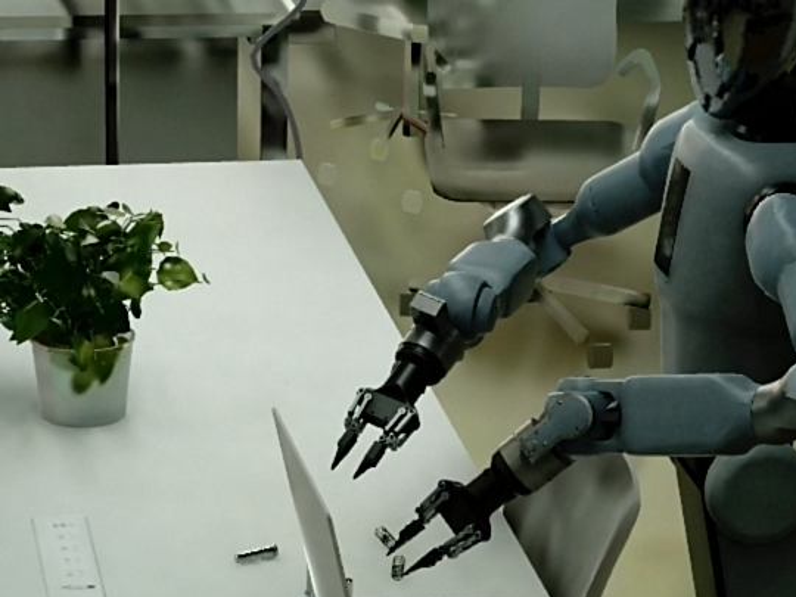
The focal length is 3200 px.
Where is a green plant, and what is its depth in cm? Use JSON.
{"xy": [84, 354], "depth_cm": 459.5}
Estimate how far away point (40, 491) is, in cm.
442.5
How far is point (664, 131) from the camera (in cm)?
436.3
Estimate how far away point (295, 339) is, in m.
5.068
